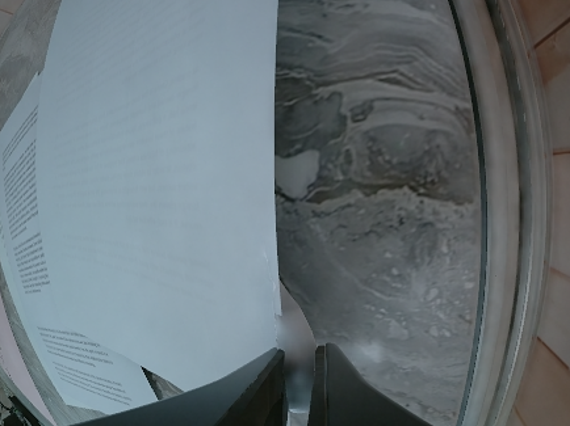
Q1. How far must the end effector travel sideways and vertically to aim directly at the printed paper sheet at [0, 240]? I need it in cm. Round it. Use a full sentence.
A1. Centering the claw on the printed paper sheet at [0, 240] means moving it 36 centimetres left and 1 centimetre up.

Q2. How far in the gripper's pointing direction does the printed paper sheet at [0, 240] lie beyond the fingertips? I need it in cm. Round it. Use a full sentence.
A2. Moving straight along its axis, the tool tip reaches the level of the printed paper sheet at [0, 240] after 10 centimetres.

